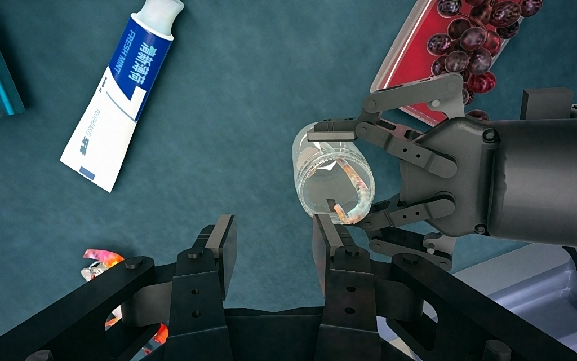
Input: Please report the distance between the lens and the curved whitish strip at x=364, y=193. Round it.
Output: The depth is 0.24 meters.
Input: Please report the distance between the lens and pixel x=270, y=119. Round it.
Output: The depth is 0.33 meters.
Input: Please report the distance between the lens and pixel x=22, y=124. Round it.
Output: The depth is 0.32 meters.
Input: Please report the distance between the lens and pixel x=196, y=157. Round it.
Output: The depth is 0.34 meters.
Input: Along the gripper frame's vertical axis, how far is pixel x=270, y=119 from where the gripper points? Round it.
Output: The up/down move of the end effector in its own frame that lines it up with pixel x=270, y=119 is 0.04 meters up.
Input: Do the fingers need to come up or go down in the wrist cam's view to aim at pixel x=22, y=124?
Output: Up, in its own frame.
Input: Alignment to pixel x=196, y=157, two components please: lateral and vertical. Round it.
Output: Roughly 0.08 meters to the left and 0.00 meters up.
